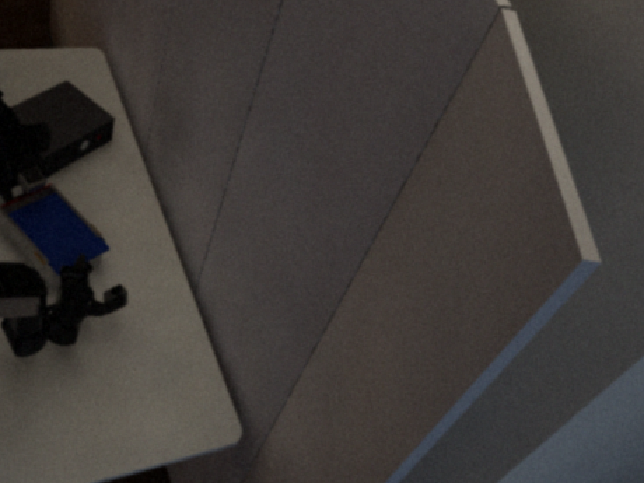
Q: From the camera, how far is pixel 317,375 in millimetres?
A: 1237
Q: Is pixel 391,91 less than 2000 millimeters from the camera?
A: yes
Q: For this image, determine the depth of the blue rectangular panel at 49,217. In millimetres, please.
A: 1671
Q: Depth of pixel 346,65 from the viewer in millimetres?
A: 1055
Q: So how far away from us is pixel 342,161 in this picture in millimetres?
A: 1104
